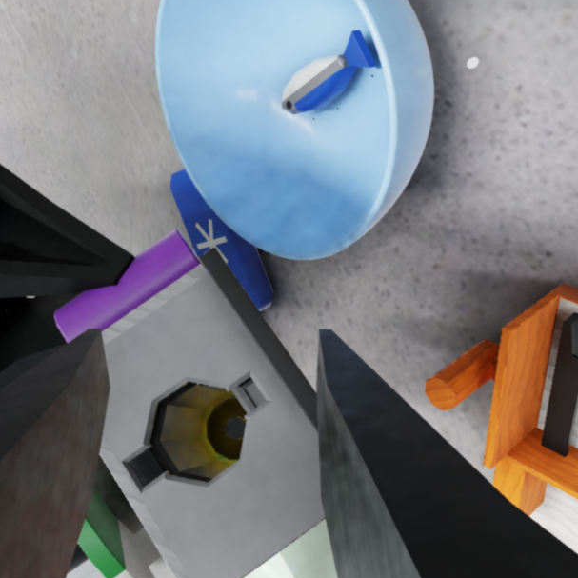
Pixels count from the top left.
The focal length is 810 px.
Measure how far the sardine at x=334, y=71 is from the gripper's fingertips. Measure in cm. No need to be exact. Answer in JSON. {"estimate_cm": 23}
